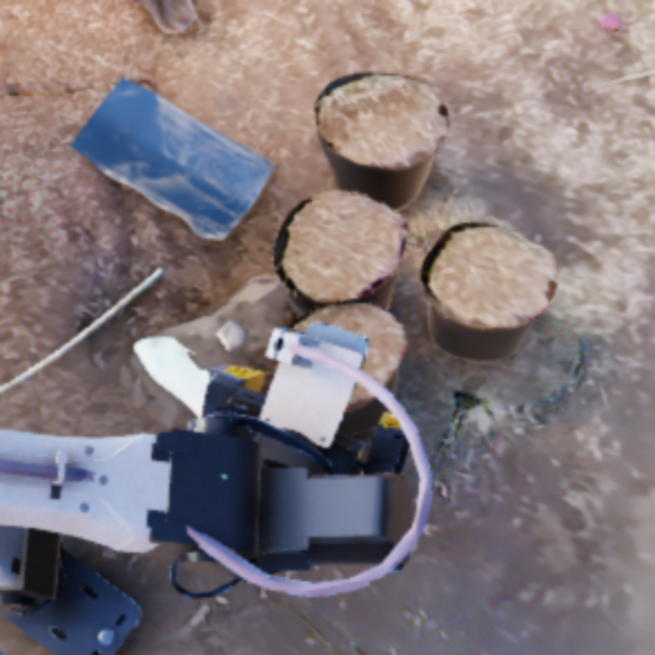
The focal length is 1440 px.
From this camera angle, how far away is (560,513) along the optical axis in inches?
46.74

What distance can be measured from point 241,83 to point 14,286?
0.890 feet

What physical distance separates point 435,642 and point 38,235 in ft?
1.612

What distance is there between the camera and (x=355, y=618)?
116.8 cm

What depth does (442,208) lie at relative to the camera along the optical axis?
1278 millimetres

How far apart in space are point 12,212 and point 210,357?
0.226m

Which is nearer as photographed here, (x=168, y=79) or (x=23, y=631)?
(x=23, y=631)

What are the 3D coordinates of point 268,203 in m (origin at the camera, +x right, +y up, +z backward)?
(-0.052, 0.109, -1.280)

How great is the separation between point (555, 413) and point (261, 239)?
297 mm

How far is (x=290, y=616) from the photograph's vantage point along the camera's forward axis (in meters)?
1.167

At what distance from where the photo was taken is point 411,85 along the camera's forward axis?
120.6 cm

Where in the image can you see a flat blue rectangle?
[130, 137]

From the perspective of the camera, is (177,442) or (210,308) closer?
(177,442)

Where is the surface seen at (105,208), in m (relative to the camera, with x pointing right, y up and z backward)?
(-0.196, 0.105, -1.281)

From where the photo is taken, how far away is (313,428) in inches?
38.17

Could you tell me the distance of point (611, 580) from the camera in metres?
1.164

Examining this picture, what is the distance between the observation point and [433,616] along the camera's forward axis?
3.831 ft
